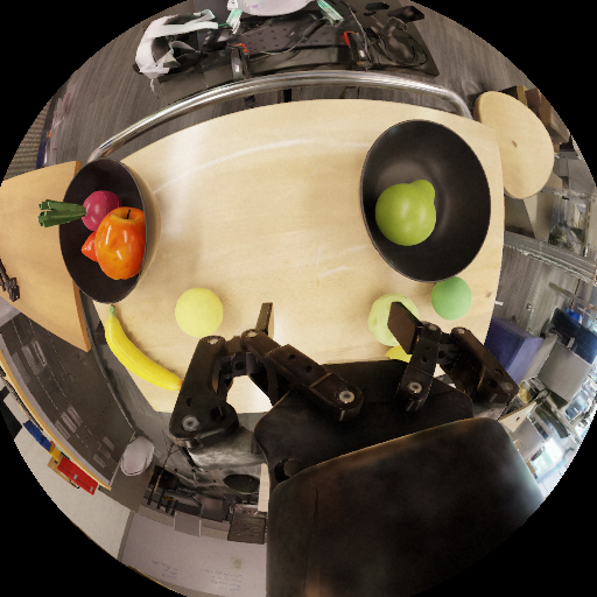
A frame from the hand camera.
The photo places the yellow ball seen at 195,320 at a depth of 21.5 cm.
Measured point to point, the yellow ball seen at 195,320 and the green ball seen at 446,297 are 29.6 cm apart.
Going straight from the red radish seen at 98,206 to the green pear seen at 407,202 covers 32.6 cm.
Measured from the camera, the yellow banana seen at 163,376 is 29.0 cm away.
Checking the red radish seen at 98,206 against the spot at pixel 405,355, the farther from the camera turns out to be the spot at pixel 405,355.
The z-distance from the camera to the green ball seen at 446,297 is 23.2 cm.
